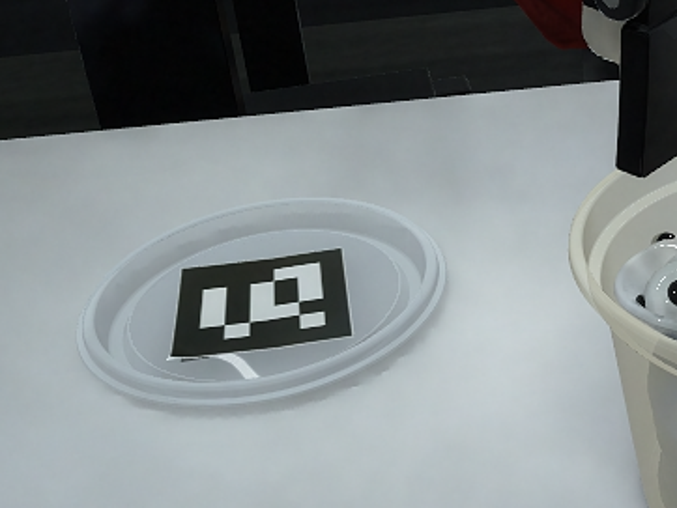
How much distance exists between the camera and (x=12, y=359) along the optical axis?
0.40 m

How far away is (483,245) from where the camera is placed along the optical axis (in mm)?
419

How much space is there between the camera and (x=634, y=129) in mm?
257

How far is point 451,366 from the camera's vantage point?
360mm

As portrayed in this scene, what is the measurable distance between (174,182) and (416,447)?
0.21 metres

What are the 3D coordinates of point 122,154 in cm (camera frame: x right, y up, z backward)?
(-9.4, 4.4, -53.5)

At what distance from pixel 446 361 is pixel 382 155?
0.494 feet

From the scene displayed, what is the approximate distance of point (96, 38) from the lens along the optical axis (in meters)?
0.77

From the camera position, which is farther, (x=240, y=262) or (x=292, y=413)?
(x=240, y=262)

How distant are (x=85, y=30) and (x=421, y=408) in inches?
19.33

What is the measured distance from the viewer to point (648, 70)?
247 mm

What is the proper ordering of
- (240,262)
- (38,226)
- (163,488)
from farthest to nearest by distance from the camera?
(38,226), (240,262), (163,488)

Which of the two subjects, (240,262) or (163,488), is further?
(240,262)

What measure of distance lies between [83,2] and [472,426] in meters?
0.51

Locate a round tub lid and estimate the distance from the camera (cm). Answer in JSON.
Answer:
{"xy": [221, 279], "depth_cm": 41.4}

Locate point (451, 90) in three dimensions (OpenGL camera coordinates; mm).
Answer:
(174, 252, -1827)

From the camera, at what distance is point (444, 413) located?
0.34 metres

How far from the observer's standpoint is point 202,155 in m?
0.52
